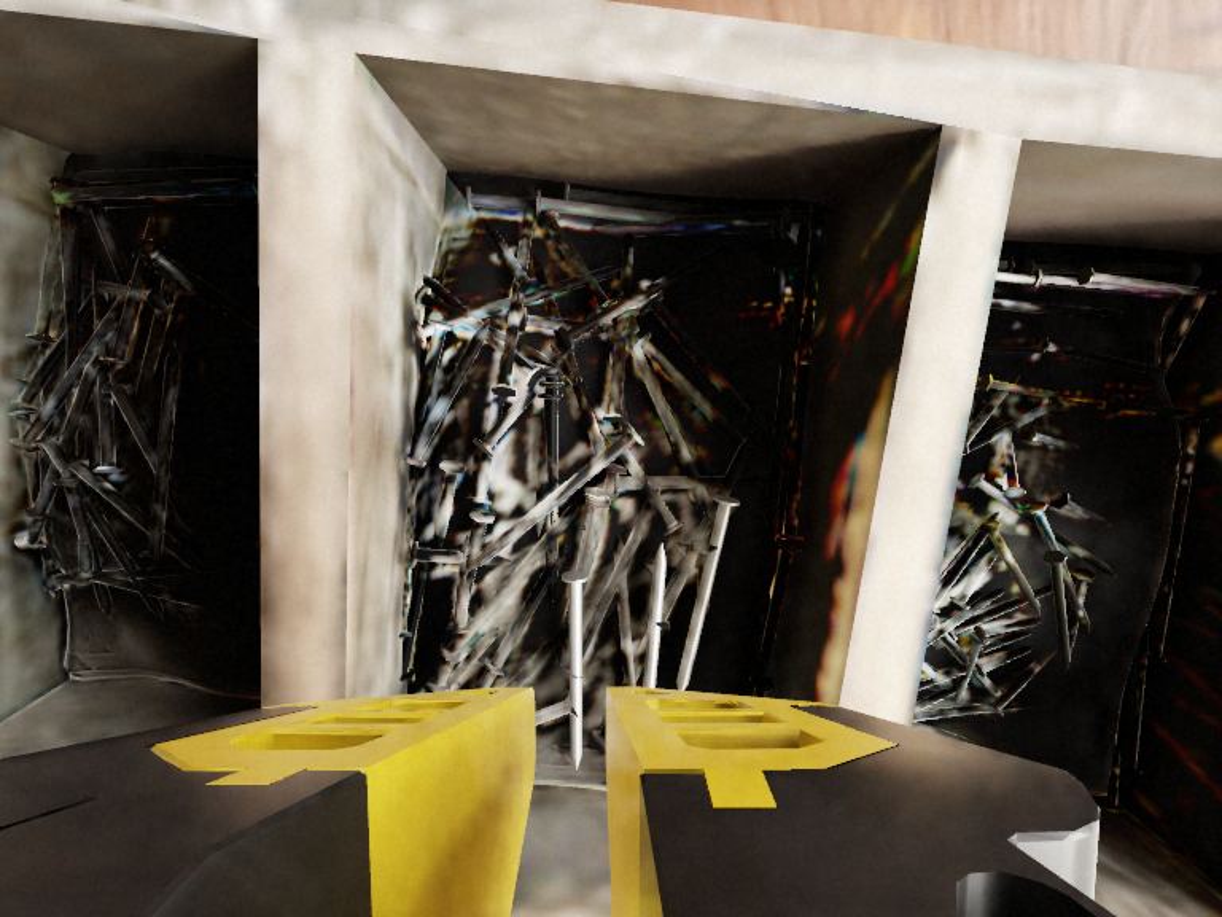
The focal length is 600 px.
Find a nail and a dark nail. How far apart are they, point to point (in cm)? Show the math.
Nail: pixel (490, 553), depth: about 11.3 cm
Dark nail: pixel (156, 524), depth: about 13.2 cm
Difference across the image: about 7.8 cm
Depth difference = 13.2 - 11.3 = 1.9 cm
Straight-line distance = sqrt(difference across the image^2 + depth difference^2) = sqrt(7.8^2 + 1.9^2) = 8.0 cm
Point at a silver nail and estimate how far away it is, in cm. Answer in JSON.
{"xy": [689, 650], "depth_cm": 11.8}
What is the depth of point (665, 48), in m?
0.081
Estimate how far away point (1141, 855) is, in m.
0.129
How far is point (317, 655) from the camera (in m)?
0.093
